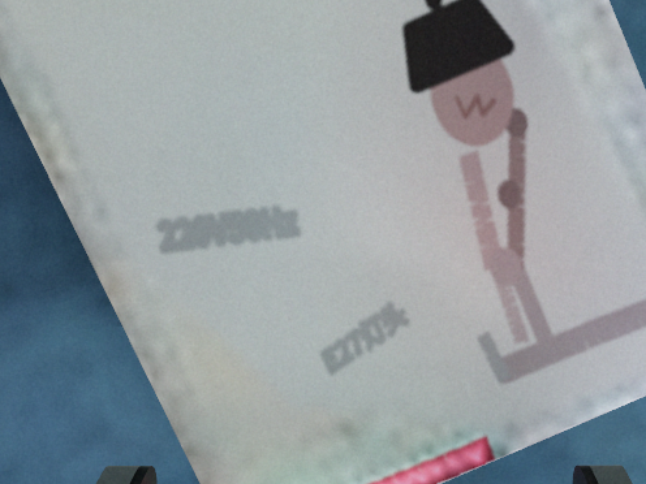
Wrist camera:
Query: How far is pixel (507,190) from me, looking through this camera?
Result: 153 mm
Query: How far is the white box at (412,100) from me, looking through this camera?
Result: 150 mm
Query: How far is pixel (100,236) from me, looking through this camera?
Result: 157 mm
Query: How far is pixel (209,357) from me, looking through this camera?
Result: 161 mm
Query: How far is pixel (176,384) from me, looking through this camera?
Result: 162 mm
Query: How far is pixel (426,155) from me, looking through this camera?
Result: 152 mm
